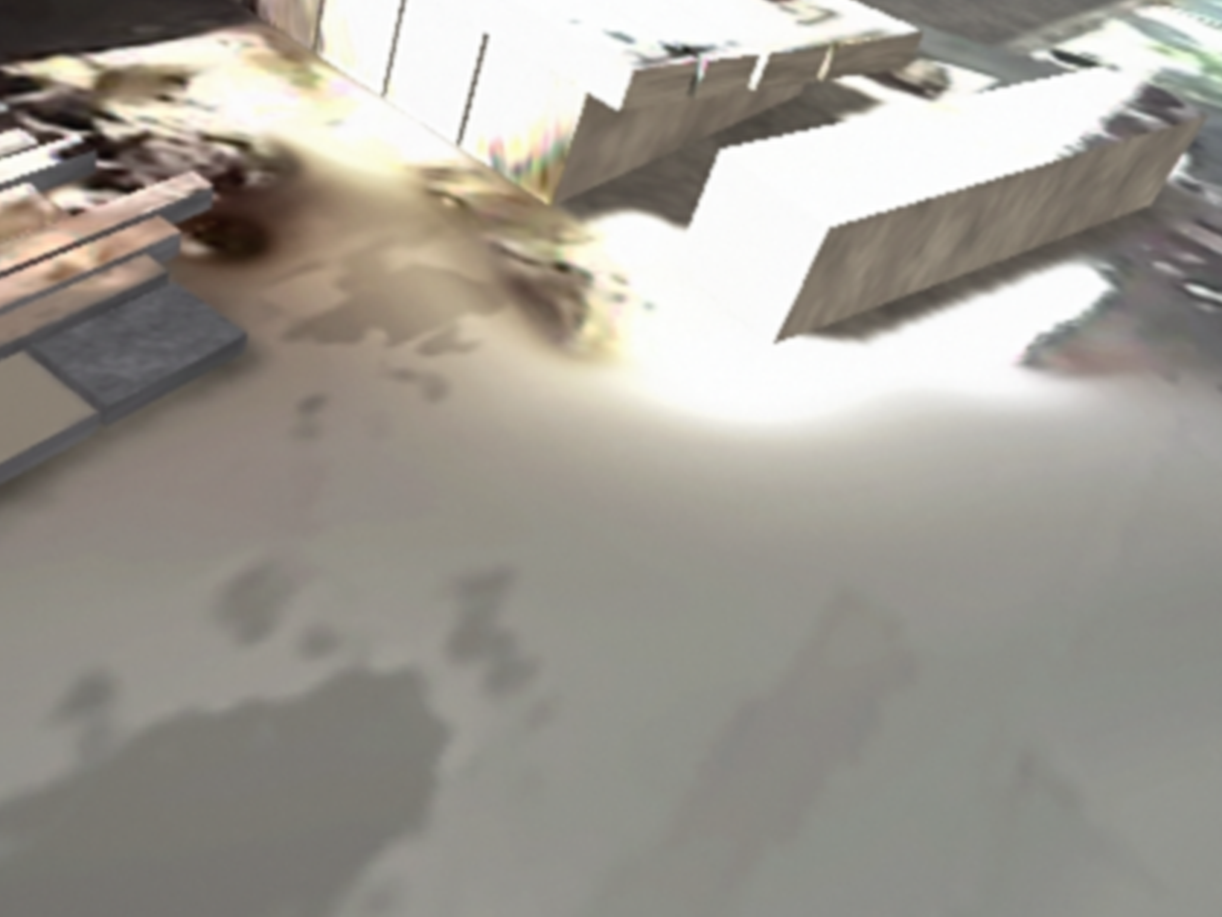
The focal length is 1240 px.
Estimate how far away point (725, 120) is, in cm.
82.9
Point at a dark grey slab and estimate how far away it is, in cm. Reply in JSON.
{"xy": [161, 344], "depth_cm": 51.8}
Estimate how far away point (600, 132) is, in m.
0.698
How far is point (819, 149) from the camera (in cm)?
66.3
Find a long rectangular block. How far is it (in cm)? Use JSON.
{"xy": [813, 251], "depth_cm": 60.7}
